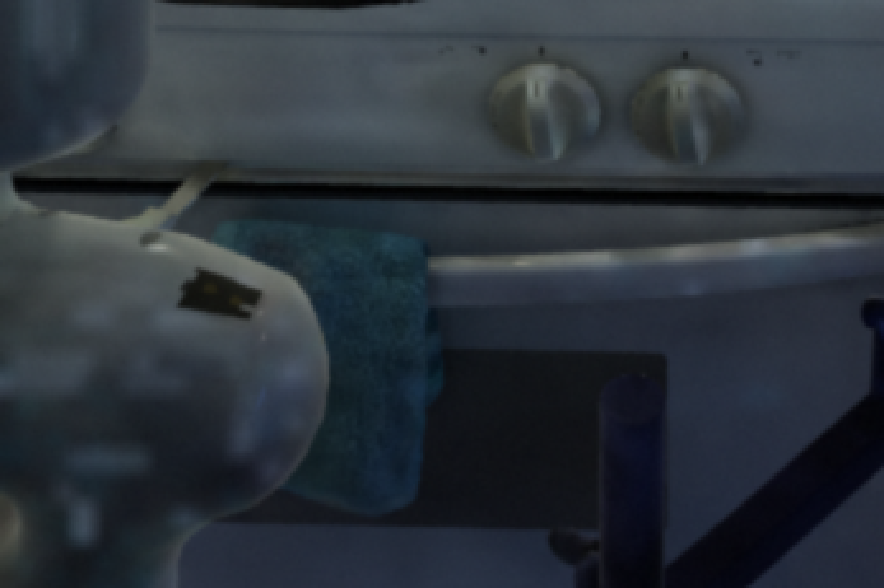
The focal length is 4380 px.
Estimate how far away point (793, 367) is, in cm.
242.9
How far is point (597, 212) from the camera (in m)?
2.360
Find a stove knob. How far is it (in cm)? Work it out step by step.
Position in the image: (541, 108)
Opposite edges: (489, 113), (598, 113)
Apparent size = 598 - 489 = 109 px
Real size ≈ 5.8 cm
Distance from the camera = focal length · real size / apparent size = 4380 · 5.8 / 109 = 233.1 cm
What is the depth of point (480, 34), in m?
2.290
